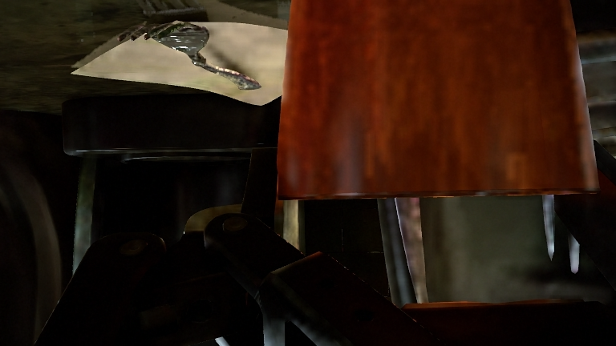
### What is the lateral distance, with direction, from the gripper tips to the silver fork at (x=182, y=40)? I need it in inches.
Just about 3 in left.

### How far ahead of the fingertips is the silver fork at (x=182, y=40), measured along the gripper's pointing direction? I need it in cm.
15 cm or so.

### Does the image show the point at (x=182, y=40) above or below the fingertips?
The point at (x=182, y=40) appears above the fingertips in the image.

